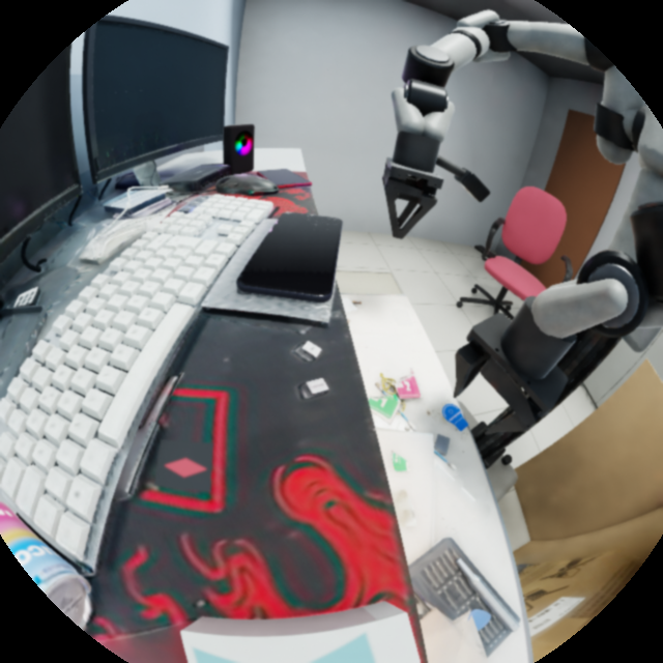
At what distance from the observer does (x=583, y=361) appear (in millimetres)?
427

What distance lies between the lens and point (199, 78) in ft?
1.24

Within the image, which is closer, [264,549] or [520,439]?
[264,549]

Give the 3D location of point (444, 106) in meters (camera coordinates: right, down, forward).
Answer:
(0.142, -0.281, 0.229)

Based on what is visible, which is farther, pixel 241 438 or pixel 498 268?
pixel 498 268

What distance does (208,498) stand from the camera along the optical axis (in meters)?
0.10

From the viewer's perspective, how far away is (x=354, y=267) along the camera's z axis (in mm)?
2085

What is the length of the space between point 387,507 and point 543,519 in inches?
50.45

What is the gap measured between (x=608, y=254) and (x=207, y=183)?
0.57 m

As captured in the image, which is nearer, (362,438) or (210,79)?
(362,438)

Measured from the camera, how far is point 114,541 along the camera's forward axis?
0.07 meters

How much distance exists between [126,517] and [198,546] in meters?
0.04

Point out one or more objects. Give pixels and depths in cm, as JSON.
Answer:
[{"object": "black phone", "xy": [286, 255], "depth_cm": 22.9}, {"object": "white keyboard", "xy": [106, 354], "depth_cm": 13.2}, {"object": "office chair", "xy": [505, 271], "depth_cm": 146.5}]

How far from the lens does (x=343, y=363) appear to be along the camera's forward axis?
0.564 feet

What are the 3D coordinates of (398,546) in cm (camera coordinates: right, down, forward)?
(3.1, 10.1, 9.5)

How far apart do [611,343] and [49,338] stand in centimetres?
85.3

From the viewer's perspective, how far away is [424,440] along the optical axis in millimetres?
283

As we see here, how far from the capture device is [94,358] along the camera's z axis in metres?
0.13
